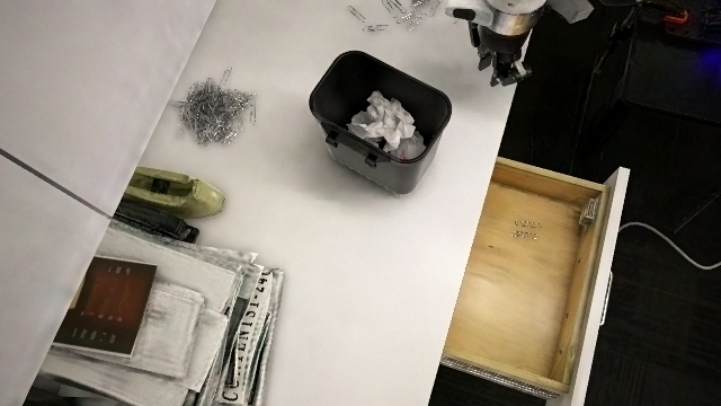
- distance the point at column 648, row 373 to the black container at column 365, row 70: 51.1 inches.
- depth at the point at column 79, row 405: 33.2 inches.
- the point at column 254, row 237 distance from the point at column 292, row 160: 5.7 inches.
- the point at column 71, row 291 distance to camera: 16.9 inches.
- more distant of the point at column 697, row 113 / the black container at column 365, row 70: The point at column 697, row 113.
